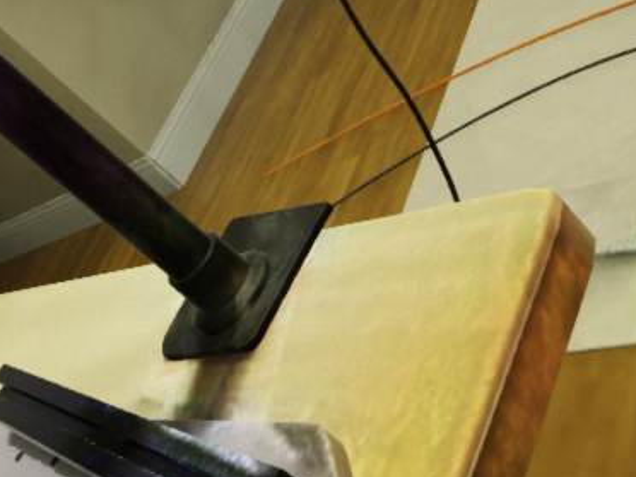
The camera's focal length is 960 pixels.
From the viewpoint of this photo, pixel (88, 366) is 52 cm away.
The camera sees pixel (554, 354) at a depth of 32 cm.
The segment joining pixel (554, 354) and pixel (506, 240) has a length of 5 cm.
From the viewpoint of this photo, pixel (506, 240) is 34 cm away.
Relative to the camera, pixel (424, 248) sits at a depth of 38 cm.
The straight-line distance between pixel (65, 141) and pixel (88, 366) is 18 cm.
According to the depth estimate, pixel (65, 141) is 39 cm from the camera.
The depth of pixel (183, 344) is 45 cm.
